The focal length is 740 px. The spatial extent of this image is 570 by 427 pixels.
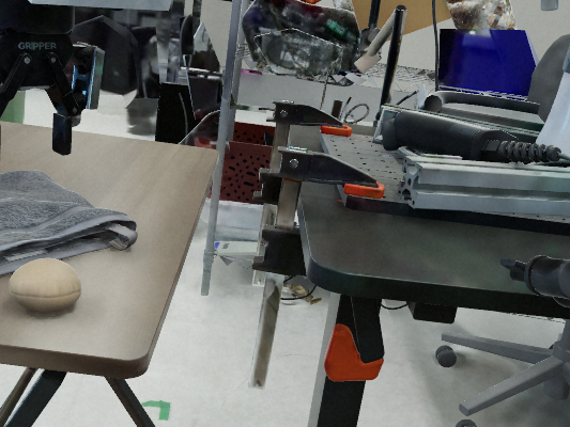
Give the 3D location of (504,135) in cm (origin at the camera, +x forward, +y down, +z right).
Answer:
(77.1, -8.1, 22.7)

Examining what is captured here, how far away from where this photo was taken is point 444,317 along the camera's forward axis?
2.008 feet

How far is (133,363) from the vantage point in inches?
20.17

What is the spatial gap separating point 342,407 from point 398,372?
115.5 centimetres

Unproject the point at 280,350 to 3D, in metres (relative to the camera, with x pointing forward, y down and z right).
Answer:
(2.018, 0.374, -0.012)

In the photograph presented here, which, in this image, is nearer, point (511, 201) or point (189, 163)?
point (511, 201)

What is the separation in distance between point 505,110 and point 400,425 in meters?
0.970

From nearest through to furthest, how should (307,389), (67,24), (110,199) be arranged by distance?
(67,24) → (110,199) → (307,389)

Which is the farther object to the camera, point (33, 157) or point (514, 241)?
point (33, 157)

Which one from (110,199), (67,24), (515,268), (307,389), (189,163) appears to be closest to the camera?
(515,268)

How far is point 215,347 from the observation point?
1.984m

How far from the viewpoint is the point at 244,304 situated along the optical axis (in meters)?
2.261

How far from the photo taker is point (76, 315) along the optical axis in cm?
56.0

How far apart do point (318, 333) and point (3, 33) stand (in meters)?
1.640

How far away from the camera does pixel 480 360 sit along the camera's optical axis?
2128mm

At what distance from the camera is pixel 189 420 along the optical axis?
165.4 centimetres

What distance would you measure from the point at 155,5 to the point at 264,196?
383mm

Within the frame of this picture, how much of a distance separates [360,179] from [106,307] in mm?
262

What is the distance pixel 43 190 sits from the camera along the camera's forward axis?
2.488ft

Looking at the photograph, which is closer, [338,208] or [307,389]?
[338,208]

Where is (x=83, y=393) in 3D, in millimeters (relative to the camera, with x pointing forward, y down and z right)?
(1695, 414, -462)

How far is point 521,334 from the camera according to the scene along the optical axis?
91.81 inches

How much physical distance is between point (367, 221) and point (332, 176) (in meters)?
0.059
